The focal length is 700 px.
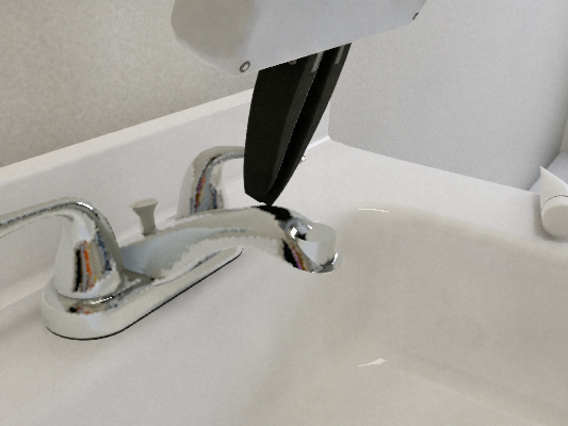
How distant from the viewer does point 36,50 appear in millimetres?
406

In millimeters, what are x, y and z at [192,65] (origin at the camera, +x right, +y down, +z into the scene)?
(-70, -112, 532)

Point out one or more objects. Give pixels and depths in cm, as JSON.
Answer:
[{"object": "white tube", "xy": [555, 183], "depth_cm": 55.2}]

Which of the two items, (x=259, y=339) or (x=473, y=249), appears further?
(x=473, y=249)

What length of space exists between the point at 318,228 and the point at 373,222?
0.203 metres

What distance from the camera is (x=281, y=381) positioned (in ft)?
1.661

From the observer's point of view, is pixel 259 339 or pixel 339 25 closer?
pixel 339 25

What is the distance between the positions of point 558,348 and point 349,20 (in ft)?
1.015

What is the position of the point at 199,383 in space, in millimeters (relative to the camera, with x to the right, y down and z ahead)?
(-51, 103, 421)

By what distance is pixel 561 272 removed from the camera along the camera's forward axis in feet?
1.632

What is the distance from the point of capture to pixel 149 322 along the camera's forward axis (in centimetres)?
38.6

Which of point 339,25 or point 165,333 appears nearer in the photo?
point 339,25

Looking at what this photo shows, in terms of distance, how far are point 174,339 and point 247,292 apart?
7.2 cm

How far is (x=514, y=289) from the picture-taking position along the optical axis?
518 millimetres

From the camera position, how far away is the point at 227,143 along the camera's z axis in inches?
21.71

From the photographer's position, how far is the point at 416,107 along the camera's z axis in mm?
987

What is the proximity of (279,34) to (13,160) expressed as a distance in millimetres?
205

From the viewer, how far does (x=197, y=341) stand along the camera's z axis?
16.22 inches
